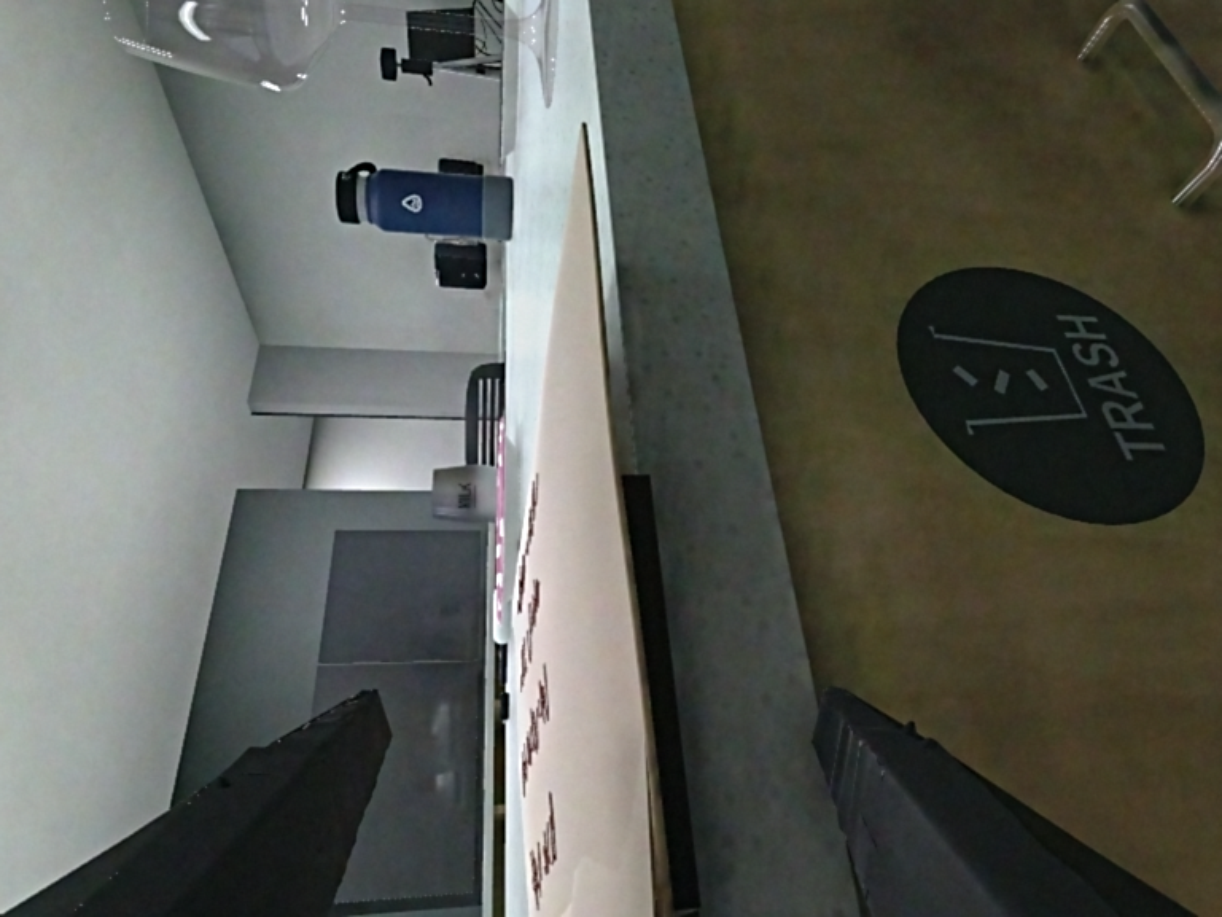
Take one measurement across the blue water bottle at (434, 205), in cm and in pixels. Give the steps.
Physical span ≈ 8.6 cm
Edge pixels: (433, 235), (437, 172)
Span in pixels = √((437 - 433)² + (235 - 172)²) = 63 px
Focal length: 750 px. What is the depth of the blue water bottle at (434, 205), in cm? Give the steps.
Depth = focal length × physical span / span in pixels = 750 × 8.6 / 63 = 102.4 cm
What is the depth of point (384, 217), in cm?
105.6
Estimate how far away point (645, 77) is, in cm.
25.6
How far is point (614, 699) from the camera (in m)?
0.127
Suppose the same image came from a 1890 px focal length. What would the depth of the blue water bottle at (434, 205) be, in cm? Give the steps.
Depth = focal length × physical span / span in pixels = 1890 × 8.6 / 63 = 258.0 cm
